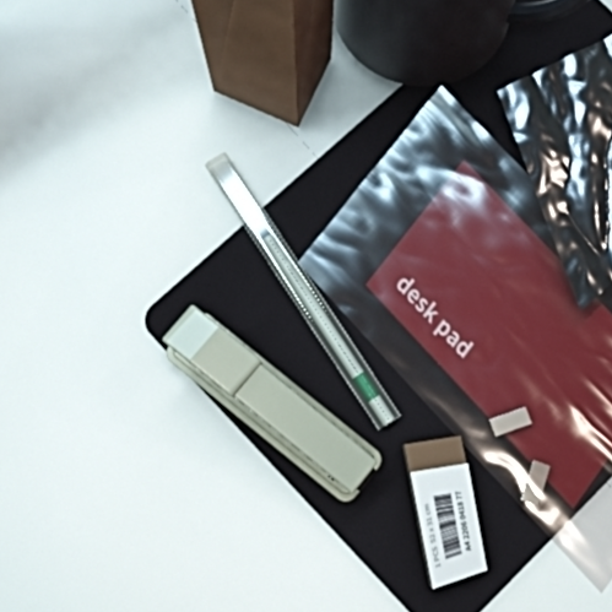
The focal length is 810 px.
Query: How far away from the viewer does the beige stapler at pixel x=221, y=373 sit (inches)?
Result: 18.7 inches
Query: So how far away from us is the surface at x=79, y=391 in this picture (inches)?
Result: 21.2 inches
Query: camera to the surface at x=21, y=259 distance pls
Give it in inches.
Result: 21.9 inches
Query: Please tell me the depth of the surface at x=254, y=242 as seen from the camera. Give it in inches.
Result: 21.9 inches
